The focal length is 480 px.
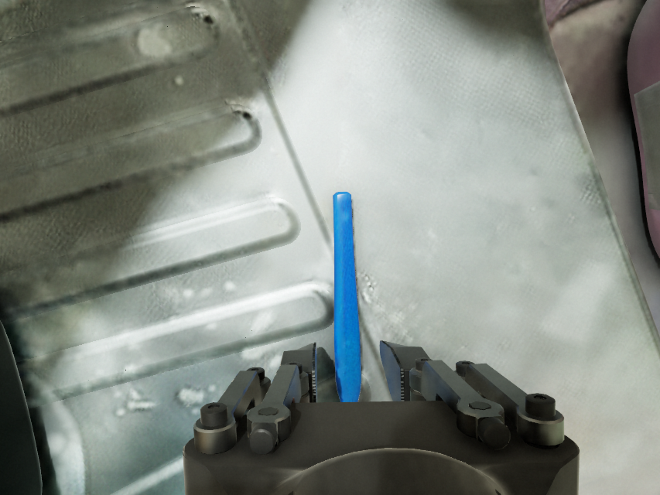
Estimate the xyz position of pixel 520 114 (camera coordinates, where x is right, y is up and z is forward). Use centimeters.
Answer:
(9.2, 6.4, 23.7)

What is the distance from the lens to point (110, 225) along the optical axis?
23.4cm

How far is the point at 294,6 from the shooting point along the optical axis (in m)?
0.229

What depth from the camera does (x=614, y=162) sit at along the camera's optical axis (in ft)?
1.177

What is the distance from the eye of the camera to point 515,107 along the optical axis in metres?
0.237

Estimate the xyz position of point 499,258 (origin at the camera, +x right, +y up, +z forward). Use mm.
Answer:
(84, -6, 243)

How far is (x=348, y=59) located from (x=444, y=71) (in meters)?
0.047

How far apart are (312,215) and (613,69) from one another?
266 mm

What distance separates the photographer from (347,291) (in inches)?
9.15

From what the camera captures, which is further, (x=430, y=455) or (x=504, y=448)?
(x=504, y=448)

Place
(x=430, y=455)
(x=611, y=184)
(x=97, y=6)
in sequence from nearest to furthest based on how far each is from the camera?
1. (x=430, y=455)
2. (x=97, y=6)
3. (x=611, y=184)

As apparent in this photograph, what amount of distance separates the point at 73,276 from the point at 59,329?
0.029 meters

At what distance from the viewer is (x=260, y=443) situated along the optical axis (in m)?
0.109

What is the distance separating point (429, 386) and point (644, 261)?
0.297 m

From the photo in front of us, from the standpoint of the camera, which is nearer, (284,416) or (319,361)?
(284,416)

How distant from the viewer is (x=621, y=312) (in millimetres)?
247

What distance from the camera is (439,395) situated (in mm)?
140
